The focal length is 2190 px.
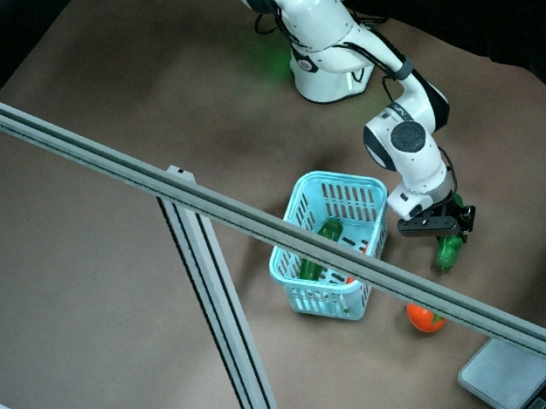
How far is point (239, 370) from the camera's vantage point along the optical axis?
143.54 inches

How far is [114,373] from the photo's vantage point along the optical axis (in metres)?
4.469

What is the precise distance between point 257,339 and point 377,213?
0.363 meters

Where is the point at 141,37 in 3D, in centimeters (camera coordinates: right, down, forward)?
(-30.0, -38.0, 497.9)

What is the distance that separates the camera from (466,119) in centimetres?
468.0

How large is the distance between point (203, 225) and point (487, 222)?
52.00 inches

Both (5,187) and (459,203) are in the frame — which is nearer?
(459,203)

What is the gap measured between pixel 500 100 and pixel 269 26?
57.8cm

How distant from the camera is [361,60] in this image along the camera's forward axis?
4.191 meters

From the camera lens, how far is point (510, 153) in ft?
15.104

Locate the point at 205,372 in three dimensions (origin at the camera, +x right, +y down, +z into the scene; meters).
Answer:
(-0.136, 0.342, 4.431)

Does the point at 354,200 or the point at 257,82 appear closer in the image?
the point at 354,200

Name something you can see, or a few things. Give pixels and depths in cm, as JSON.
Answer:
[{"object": "green cucumber", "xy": [451, 252], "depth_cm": 443.4}, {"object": "blue shopping basket", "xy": [378, 190], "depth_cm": 444.1}]

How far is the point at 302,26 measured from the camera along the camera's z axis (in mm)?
4141

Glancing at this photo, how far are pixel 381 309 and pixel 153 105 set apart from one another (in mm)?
773

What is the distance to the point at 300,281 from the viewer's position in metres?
4.338

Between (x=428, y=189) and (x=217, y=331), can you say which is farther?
(x=428, y=189)

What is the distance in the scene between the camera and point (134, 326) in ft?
14.853
